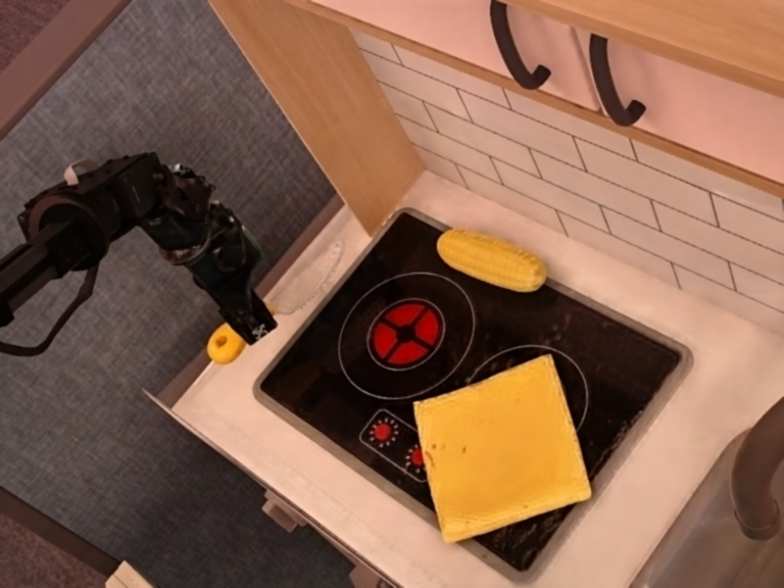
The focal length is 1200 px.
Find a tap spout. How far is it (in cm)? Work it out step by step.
Location: (752, 485)
Endpoints: (732, 467), (777, 468)
Span in the image = √((777 - 732)² + (468 - 467)²) = 45 px
True span ≈ 2.3 cm
Depth = focal length × true span / span in the image = 1200 × 2.3 / 45 = 61.3 cm
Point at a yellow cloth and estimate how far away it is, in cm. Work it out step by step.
Location: (502, 456)
Endpoints: (426, 473), (573, 424)
Span in the image = √((573 - 426)² + (473 - 424)²) = 155 px
True span ≈ 10.5 cm
Depth = focal length × true span / span in the image = 1200 × 10.5 / 155 = 81.3 cm
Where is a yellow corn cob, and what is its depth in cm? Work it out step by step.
Location: (488, 259)
Endpoints: (484, 280), (499, 238)
Span in the image = √((499 - 484)² + (280 - 238)²) = 45 px
True span ≈ 3.3 cm
Depth = focal length × true span / span in the image = 1200 × 3.3 / 45 = 88.0 cm
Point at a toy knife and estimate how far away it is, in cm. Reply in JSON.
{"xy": [316, 276], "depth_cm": 89.3}
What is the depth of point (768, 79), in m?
0.364
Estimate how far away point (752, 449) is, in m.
0.585
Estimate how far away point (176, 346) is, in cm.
103.1
